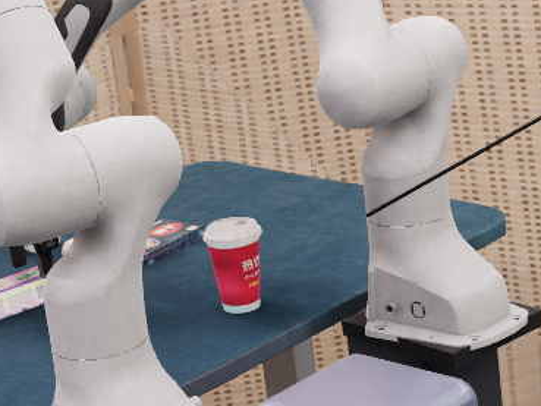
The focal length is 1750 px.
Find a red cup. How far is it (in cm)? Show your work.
Location: (242, 298)
Opposite edges: (215, 279), (259, 274)
Apparent size = sqrt((259 - 215)^2 + (279 - 274)^2) = 44 px
Actual size: about 6.1 cm
Distance = focal length * actual size / apparent size = 1750 * 6.1 / 44 = 242.6 cm
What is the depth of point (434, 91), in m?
2.24
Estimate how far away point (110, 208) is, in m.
1.92
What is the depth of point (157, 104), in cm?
347.5
